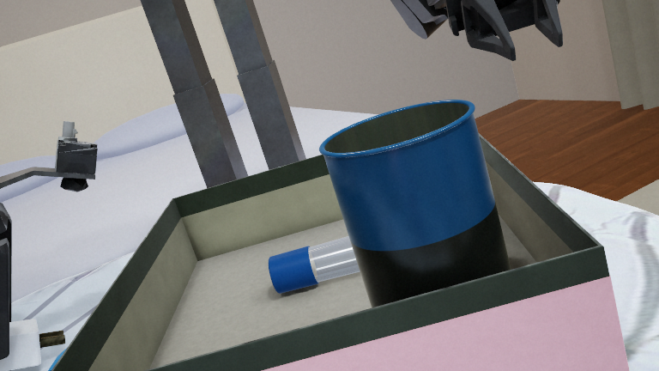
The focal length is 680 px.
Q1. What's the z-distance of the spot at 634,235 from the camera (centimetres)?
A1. Approximately 38.7 cm

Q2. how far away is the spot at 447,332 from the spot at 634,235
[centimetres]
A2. Approximately 17.5 cm

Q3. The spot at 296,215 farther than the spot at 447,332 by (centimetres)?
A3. Approximately 28.6 cm

